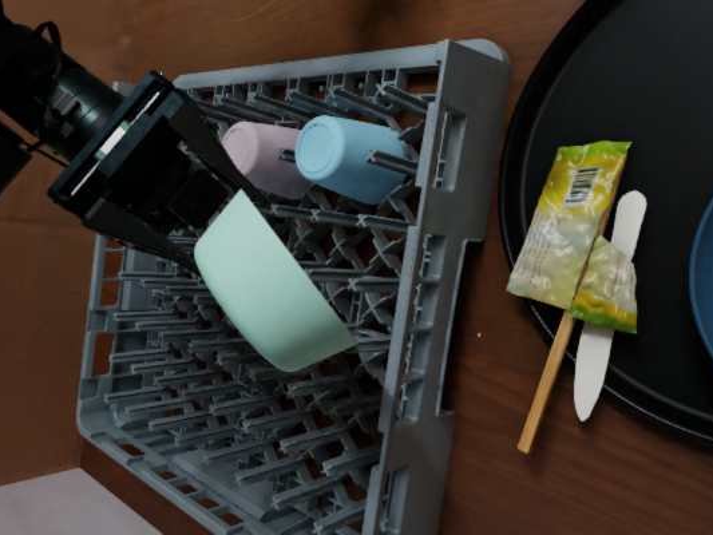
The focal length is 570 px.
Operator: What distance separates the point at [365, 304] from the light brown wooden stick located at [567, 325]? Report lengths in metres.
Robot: 0.202m
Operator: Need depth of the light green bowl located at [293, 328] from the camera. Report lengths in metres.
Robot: 0.305m
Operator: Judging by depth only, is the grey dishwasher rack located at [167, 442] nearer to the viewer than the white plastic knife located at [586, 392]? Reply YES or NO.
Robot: NO
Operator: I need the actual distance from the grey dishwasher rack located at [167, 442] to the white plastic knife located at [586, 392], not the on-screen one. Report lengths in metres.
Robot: 0.542m
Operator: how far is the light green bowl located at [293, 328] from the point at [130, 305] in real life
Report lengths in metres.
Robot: 0.535m
